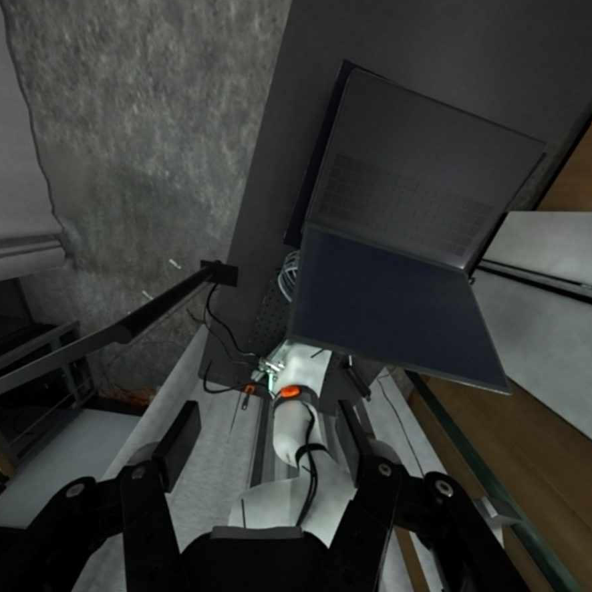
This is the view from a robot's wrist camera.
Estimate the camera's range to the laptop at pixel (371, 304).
324 mm.

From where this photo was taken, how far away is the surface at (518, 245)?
1306 mm.

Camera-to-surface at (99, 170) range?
1249 mm.

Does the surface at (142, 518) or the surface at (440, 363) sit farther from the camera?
The surface at (440, 363).

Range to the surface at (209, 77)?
1138 mm.

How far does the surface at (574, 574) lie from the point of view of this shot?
929 mm.

